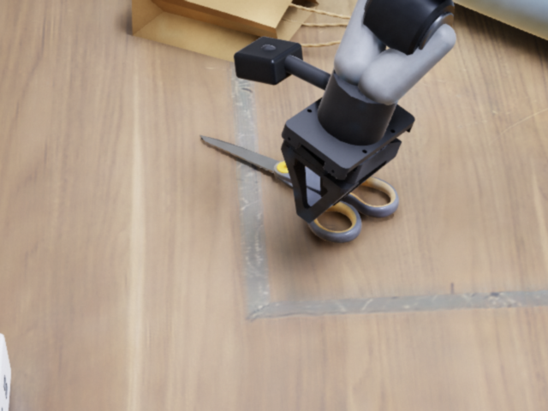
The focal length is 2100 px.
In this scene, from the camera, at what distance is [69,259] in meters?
1.772

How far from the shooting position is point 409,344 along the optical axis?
1.679 metres

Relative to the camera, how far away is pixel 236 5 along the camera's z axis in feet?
6.416

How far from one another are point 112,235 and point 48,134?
0.155m

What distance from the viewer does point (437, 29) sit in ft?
5.307

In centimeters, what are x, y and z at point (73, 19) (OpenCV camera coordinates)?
(-19.4, -18.0, 203.7)

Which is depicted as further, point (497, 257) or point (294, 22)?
point (294, 22)

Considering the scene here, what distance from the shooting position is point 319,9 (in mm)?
2035

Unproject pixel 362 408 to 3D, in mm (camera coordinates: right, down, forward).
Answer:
(69, 157, 1627)

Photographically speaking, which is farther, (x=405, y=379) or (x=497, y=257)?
(x=497, y=257)

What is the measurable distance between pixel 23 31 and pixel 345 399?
1.917ft

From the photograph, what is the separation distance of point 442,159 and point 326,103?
0.748 ft

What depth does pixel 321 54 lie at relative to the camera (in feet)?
6.497

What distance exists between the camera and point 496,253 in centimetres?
175.9

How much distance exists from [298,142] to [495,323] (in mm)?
218

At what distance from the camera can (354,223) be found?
5.829 ft

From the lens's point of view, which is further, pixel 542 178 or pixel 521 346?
pixel 542 178
